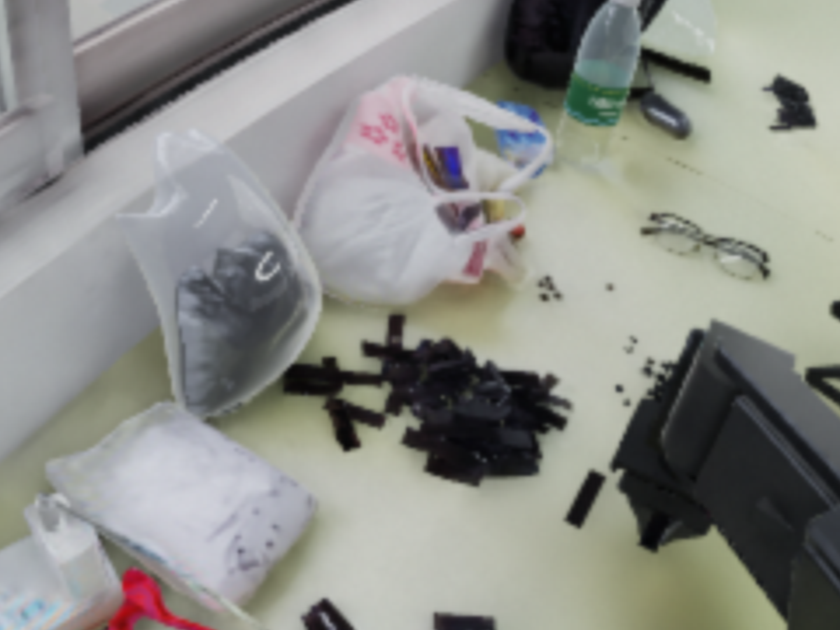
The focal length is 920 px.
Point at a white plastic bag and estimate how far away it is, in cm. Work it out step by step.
Pixel: (358, 208)
Edge pixels: (315, 166), (510, 231)
Size in the image = √((510 - 315)² + (231 - 166)²) = 206 px
True size ≈ 18.8 cm
Depth = focal length · true size / size in the image = 920 · 18.8 / 206 = 84.0 cm
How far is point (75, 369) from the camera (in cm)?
69.0
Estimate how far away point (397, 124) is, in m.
0.848
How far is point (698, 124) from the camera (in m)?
1.141
